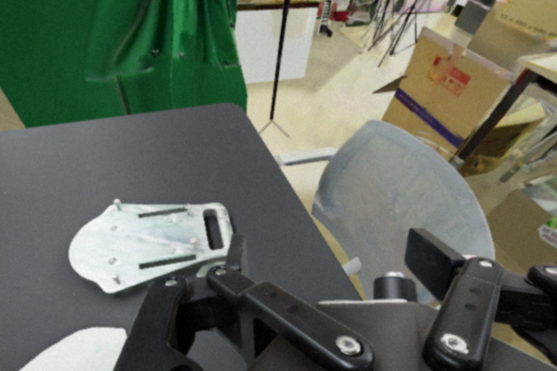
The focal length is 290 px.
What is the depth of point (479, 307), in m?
0.080
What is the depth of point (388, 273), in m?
0.265
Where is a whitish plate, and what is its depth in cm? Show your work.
Location: (120, 244)
Opposite edges: (70, 264), (226, 210)
Apparent span = √((226 − 70)² + (264 − 210)²) = 165 px
Real span ≈ 28.2 cm
Depth = focal length × real span / apparent span = 290 × 28.2 / 165 = 49.6 cm
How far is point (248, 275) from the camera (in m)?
0.516
